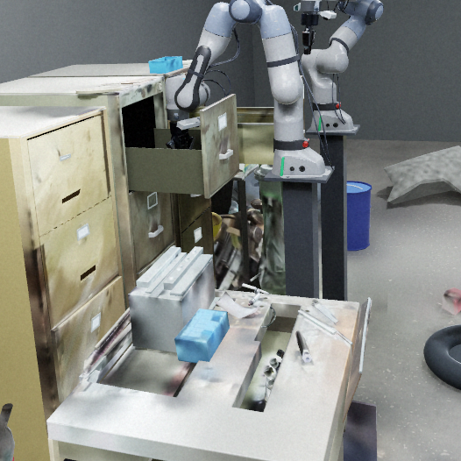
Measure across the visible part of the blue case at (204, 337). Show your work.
Real size ≈ 10.2 cm
Opposite edges: (185, 325), (218, 346)
Apparent size = √((218 − 185)² + (346 − 325)²) = 39 px
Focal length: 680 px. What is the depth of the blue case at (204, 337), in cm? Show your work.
Distance = focal length × real size / apparent size = 680 × 10.2 / 39 = 177.8 cm
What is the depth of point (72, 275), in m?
2.313
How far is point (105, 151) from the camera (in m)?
2.491
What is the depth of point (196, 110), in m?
3.268
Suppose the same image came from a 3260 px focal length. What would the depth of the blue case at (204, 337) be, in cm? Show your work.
Distance = focal length × real size / apparent size = 3260 × 10.2 / 39 = 852.6 cm
